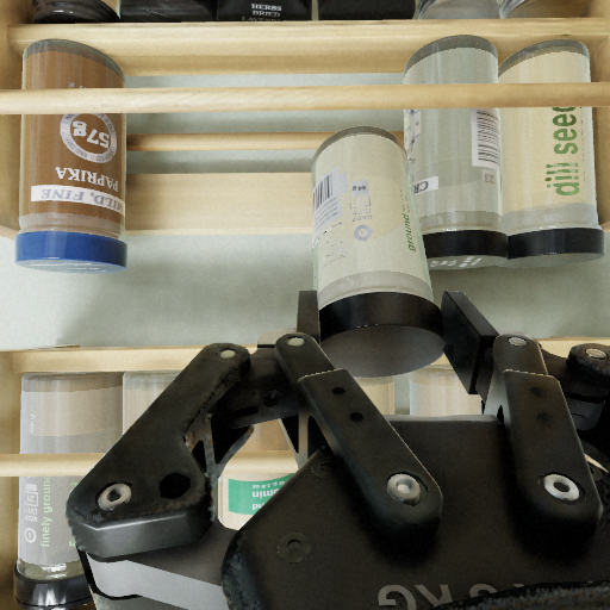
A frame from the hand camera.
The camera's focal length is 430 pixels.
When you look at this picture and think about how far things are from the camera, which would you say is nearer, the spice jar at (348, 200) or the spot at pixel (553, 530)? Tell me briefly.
Closer: the spot at pixel (553, 530)

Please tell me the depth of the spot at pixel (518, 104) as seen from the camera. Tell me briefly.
7 in from the camera.

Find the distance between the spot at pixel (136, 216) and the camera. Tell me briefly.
Maybe 10 in.

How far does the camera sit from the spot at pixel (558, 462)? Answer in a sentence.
It's 3 in away.

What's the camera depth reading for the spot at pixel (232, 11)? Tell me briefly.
Looks like 9 in.

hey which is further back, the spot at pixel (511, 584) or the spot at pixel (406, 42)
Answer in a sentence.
The spot at pixel (406, 42) is the more distant one.

